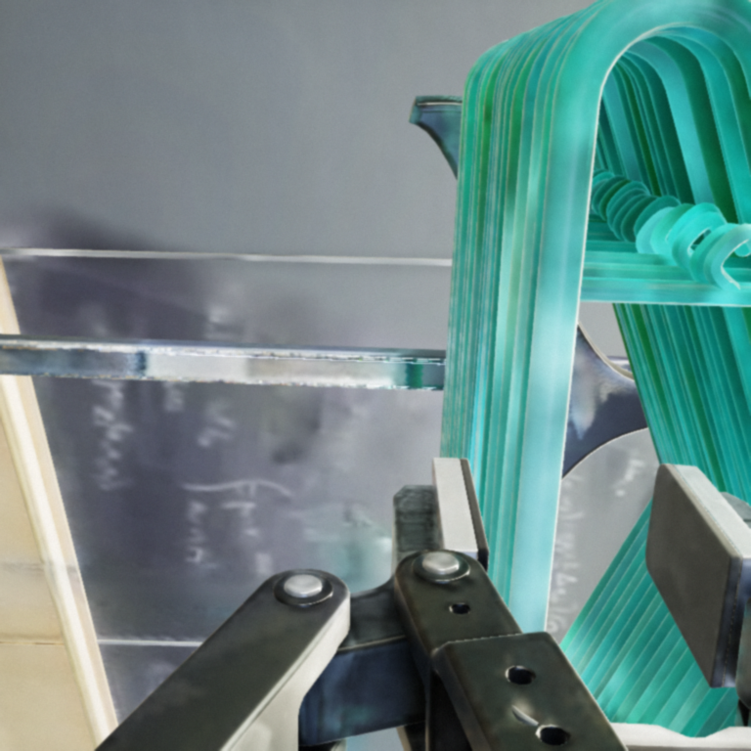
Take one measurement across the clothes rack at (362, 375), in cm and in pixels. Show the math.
Physical size ≈ 3.0 cm
Edge pixels: (221, 383), (223, 342)
Apparent size = √((223 − 221)² + (383 − 342)²) = 41 px
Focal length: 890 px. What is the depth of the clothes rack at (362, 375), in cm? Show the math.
Depth = focal length × physical size ÷ apparent size = 890 × 3.0 ÷ 41 = 65.1 cm
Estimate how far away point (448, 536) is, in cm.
13.2
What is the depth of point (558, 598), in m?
2.048
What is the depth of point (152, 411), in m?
1.753
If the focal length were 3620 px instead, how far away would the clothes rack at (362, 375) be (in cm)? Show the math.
Depth = focal length × physical size ÷ apparent size = 3620 × 3.0 ÷ 41 = 264.9 cm
